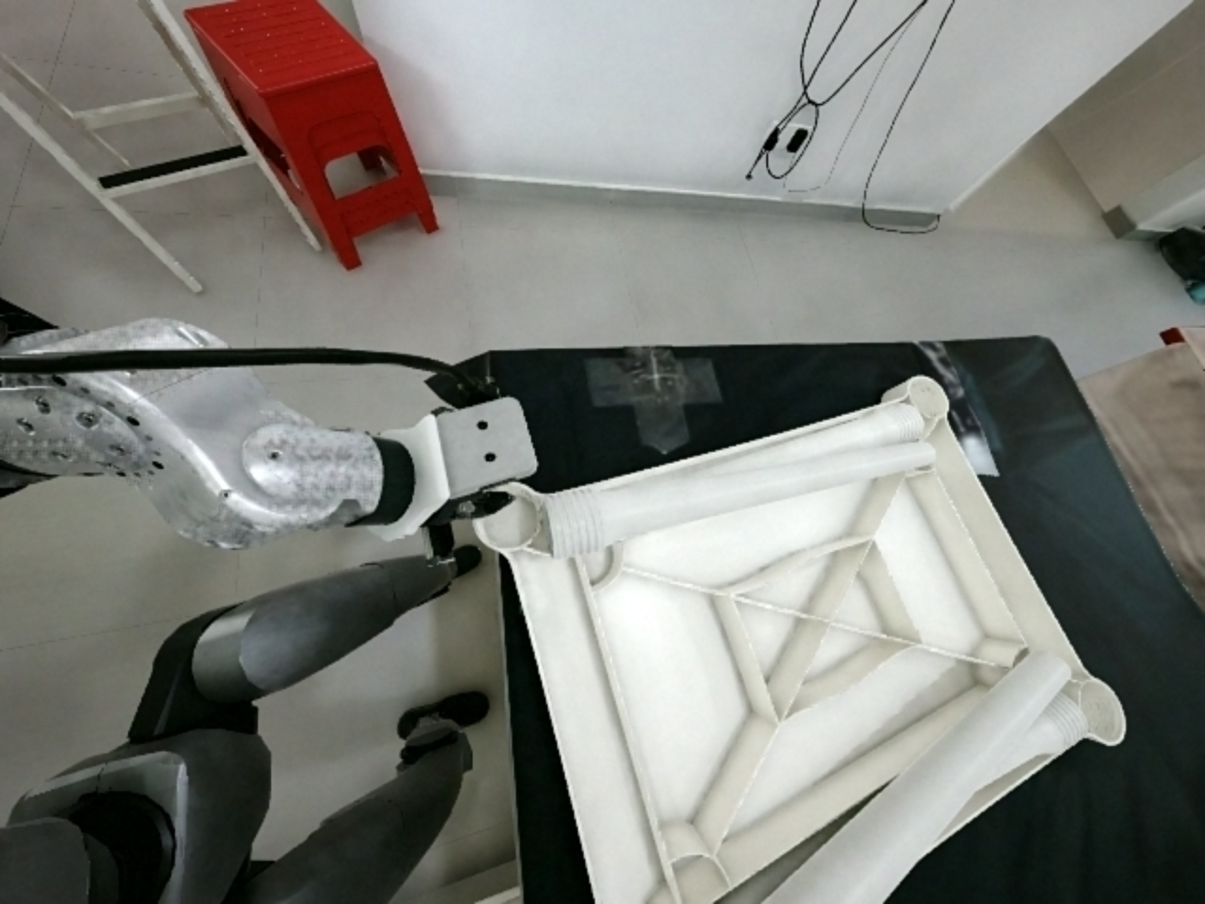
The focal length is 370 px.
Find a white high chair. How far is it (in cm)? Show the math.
Pixel: (168, 170)
Endpoints: (92, 194), (229, 106)
Size in pixels = √((229 − 92)² + (194 − 106)²) = 163 px
Physical size ≈ 37.5 cm
Distance from the camera = focal length × physical size / size in pixels = 370 × 37.5 / 163 = 85.1 cm
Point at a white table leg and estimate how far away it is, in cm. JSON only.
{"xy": [859, 854], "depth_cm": 27.2}
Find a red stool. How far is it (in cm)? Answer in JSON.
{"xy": [307, 53], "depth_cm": 84.2}
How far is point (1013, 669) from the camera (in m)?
0.363
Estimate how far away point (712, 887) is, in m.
0.278
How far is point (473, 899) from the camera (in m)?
0.782
